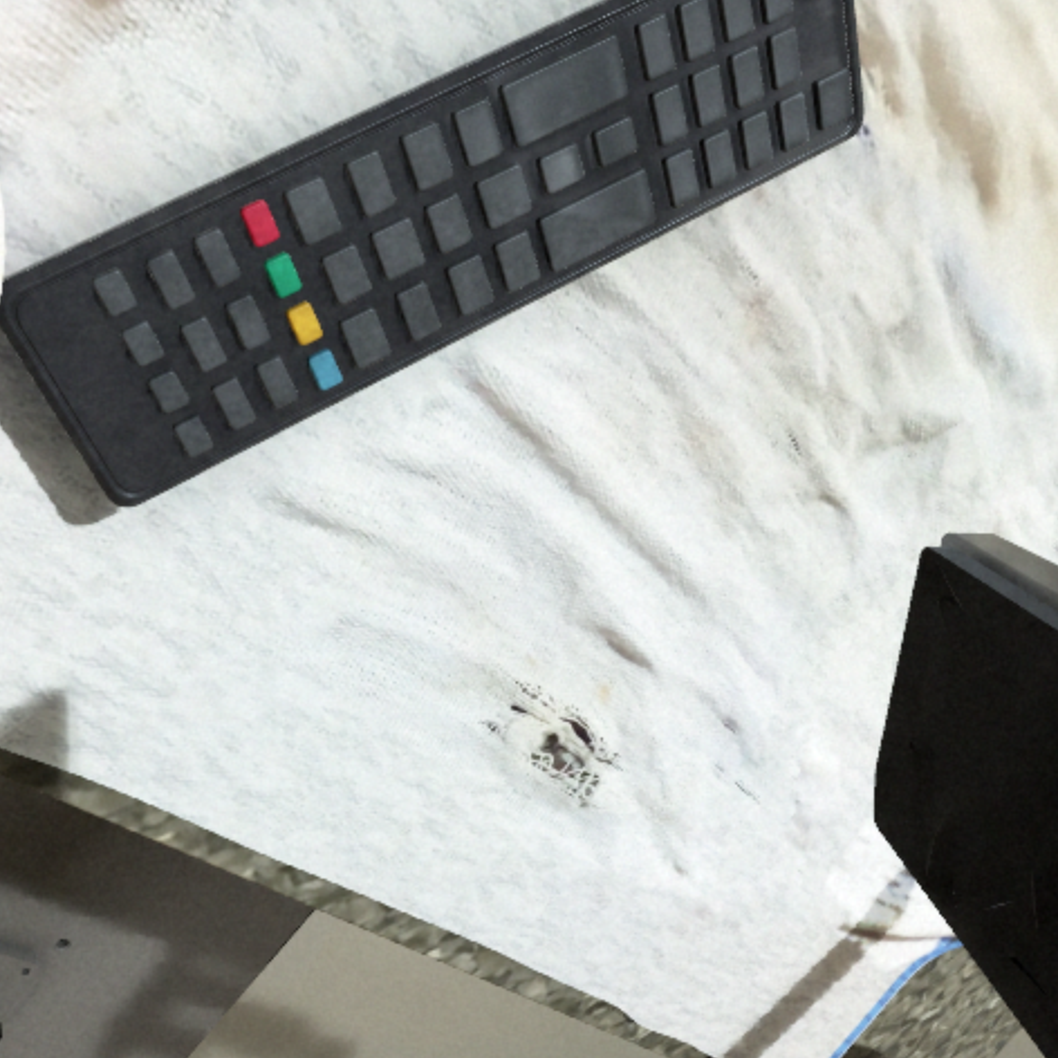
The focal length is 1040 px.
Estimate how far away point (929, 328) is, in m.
0.27
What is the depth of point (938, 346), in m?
0.27
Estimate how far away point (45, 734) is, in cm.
22.1
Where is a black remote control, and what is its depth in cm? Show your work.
Pixel: (415, 218)
Edges: (47, 402), (856, 26)
Span in the image = sqrt((856 - 47)**2 + (402 - 26)**2) = 892 px
Actual span ~ 16.7 cm
Distance = focal length * actual span / span in the image = 1040 * 16.7 / 892 = 19.5 cm
